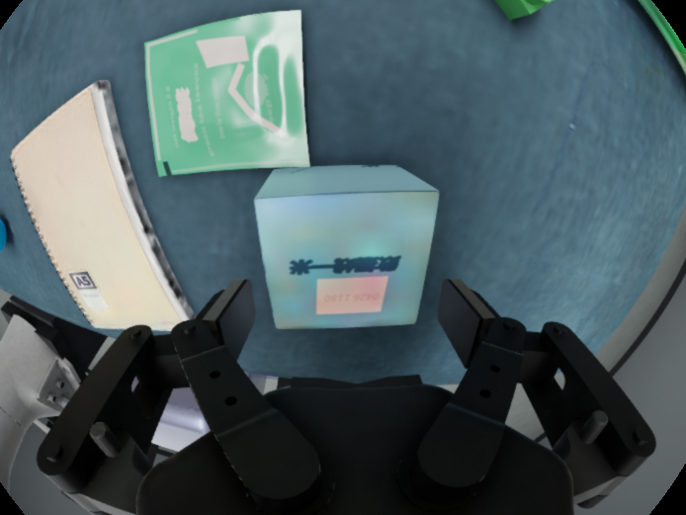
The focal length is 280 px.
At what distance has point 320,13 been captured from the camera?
11.0cm

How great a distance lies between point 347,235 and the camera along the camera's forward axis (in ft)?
0.37

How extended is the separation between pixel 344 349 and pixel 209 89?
8.96 inches

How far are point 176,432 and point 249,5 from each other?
1.663ft

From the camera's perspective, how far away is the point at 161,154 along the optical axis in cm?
14.0

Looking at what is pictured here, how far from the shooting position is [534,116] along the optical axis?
0.14m

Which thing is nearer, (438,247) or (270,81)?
(270,81)

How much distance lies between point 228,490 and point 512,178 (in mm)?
210

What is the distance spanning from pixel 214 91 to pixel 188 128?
0.03m

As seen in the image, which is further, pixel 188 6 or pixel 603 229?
pixel 603 229

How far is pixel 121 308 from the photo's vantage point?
203 mm

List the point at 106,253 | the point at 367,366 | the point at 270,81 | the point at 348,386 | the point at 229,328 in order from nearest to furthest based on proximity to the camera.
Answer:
the point at 348,386
the point at 229,328
the point at 270,81
the point at 106,253
the point at 367,366

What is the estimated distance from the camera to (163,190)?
0.523 feet

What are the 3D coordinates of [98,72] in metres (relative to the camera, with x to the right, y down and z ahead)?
(-0.166, -0.126, 0.107)

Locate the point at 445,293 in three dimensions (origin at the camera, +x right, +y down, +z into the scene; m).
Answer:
(0.045, 0.016, 0.117)

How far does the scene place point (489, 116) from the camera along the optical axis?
0.14 m

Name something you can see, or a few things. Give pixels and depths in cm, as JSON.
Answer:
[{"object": "green flat packet", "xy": [232, 82], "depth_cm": 12.2}, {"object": "light blue box", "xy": [310, 221], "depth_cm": 11.0}, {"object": "cream spiral notebook", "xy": [108, 236], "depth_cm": 16.3}]

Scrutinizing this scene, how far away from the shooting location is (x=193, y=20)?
103 millimetres
